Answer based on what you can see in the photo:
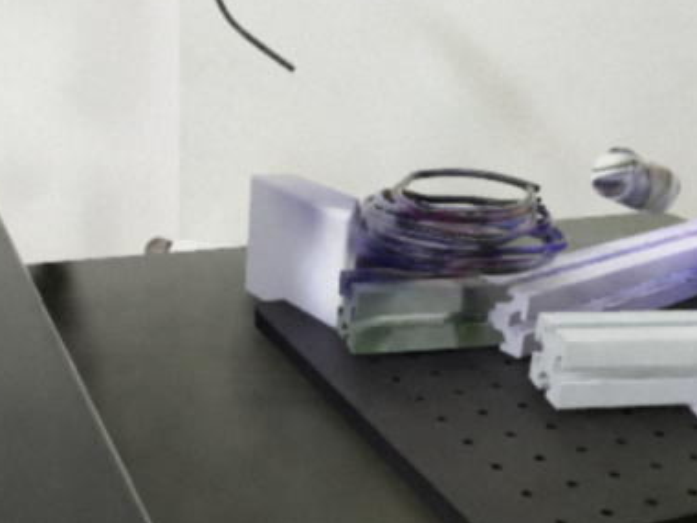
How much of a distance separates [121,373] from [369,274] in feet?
0.518

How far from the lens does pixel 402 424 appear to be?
1.661 ft

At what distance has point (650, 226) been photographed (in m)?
0.944

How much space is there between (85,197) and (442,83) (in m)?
0.555

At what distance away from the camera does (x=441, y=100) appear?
1.383 meters

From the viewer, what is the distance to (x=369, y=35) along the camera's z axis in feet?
4.476

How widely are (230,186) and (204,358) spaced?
87.5 cm

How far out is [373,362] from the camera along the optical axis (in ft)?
1.910

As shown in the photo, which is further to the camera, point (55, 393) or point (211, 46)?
point (211, 46)

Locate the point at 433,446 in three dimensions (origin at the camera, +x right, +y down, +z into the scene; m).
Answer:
(0.042, 0.092, 0.486)

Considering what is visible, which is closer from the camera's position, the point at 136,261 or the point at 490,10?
the point at 136,261

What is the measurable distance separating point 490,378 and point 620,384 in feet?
0.246

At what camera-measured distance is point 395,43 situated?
1.364 m

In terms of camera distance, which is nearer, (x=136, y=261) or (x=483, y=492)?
(x=483, y=492)

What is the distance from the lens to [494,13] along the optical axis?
133.9cm

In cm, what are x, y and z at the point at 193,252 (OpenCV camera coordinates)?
(-12.4, -0.7, 78.8)

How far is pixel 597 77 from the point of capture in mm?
1353
